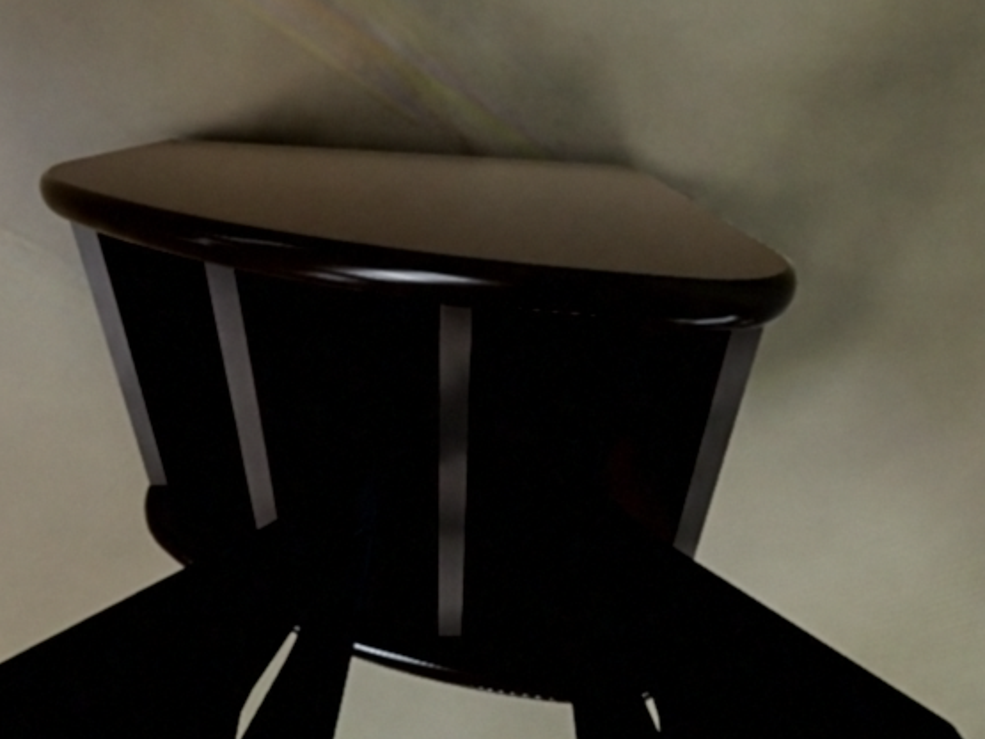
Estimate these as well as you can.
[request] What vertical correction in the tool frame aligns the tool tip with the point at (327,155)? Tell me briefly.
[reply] Around 2.2in up, I think.
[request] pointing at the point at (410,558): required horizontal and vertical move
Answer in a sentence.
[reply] Move the gripper 0.7in left and 1.6in down.
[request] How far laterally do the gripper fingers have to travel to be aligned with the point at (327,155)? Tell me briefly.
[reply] Best guess: 1.7in left.
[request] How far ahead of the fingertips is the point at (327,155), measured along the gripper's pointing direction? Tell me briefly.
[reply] 3.5in forward.
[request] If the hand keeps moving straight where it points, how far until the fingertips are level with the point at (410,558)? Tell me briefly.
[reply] About 0.8in, forward only.
